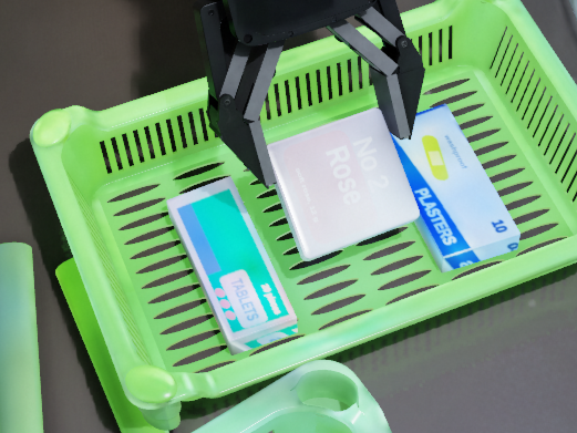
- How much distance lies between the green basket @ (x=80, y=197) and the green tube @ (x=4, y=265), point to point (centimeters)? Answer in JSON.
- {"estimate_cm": 5.6}
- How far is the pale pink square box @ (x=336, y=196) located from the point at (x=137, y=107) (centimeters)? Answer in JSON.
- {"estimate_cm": 13.6}
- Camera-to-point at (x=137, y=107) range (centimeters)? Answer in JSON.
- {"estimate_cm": 78.2}
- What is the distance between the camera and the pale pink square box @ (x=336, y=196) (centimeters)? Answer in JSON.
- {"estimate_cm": 73.0}
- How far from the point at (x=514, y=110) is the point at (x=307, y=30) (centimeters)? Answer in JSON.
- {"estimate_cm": 19.2}
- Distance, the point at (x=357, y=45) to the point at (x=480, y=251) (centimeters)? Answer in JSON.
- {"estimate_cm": 14.2}
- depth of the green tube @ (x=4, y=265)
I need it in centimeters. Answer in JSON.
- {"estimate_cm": 75.5}
